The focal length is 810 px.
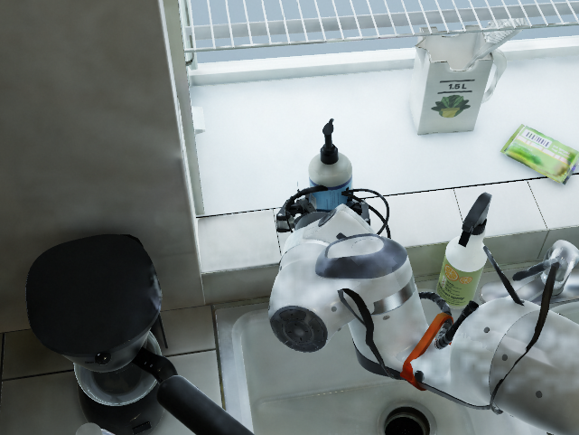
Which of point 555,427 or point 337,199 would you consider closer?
point 555,427

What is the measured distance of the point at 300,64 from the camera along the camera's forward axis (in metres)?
1.54

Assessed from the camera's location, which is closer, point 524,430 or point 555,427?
point 555,427

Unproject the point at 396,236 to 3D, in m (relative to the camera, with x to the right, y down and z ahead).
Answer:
(0.177, 0.031, 1.326)

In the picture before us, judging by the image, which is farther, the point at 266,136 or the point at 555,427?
the point at 266,136

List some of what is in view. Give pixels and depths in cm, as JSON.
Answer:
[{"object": "black coffee maker", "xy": [97, 303], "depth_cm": 105.8}, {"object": "green packet", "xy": [527, 152], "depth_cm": 141.5}]

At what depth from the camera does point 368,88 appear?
1539 millimetres

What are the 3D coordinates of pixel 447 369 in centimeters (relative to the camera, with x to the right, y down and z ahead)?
(17.9, 17.3, 90.2)

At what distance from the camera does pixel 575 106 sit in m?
1.51

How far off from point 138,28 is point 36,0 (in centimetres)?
10.3

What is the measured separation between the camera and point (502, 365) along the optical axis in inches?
29.01

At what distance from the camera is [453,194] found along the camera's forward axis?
1379 mm

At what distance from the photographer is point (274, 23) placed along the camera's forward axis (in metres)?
1.15

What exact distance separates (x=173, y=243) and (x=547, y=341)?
25.13 inches

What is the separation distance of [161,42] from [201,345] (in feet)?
1.81

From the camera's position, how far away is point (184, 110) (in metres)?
1.16

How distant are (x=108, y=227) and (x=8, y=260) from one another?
0.489 ft

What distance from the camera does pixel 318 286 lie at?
0.95 m
